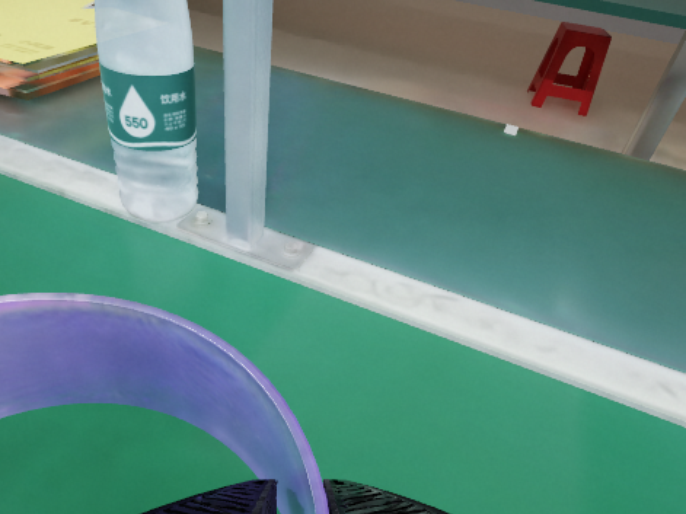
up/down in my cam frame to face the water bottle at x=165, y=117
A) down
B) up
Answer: B
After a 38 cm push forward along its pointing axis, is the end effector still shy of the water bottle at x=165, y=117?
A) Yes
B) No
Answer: B
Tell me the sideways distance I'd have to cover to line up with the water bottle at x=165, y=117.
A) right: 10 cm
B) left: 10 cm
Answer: B
